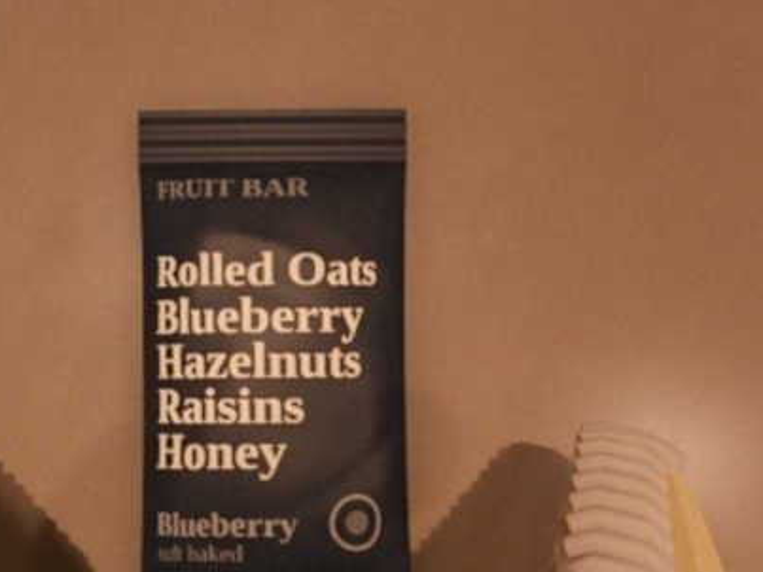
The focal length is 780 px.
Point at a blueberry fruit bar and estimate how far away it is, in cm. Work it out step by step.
Location: (279, 360)
Edges: (141, 390), (404, 390)
Apparent size = 404 - 141 = 263 px
True size ≈ 5.8 cm
Distance from the camera = focal length · true size / apparent size = 780 · 5.8 / 263 = 17.2 cm
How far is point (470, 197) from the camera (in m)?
0.18
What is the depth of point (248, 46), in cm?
18.6
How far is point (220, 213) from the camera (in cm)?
17.1
